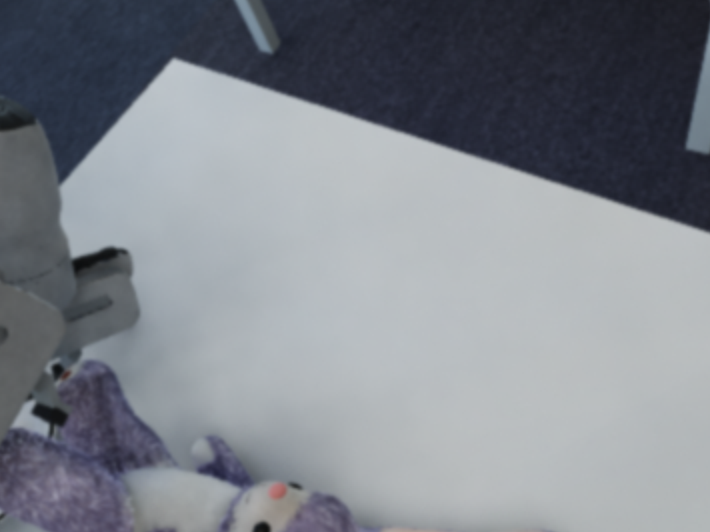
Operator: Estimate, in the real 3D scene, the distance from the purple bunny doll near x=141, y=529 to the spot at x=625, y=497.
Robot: About 13.8 inches
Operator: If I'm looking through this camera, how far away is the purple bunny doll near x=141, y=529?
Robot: About 19.2 inches
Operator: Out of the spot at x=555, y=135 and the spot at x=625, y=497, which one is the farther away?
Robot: The spot at x=555, y=135
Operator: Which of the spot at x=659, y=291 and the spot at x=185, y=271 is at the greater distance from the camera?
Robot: The spot at x=185, y=271
